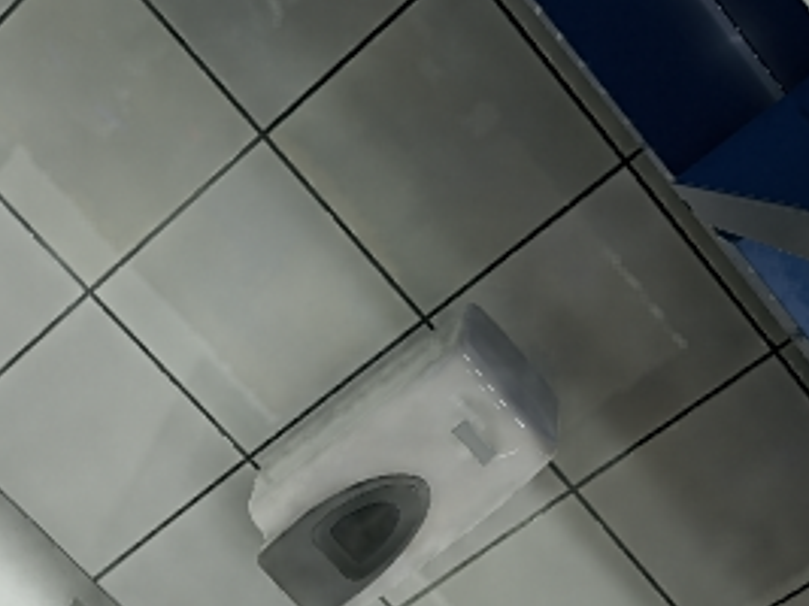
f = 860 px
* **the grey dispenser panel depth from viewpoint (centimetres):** 65.2
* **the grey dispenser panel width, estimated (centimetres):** 7.5
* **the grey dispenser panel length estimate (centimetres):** 14.2
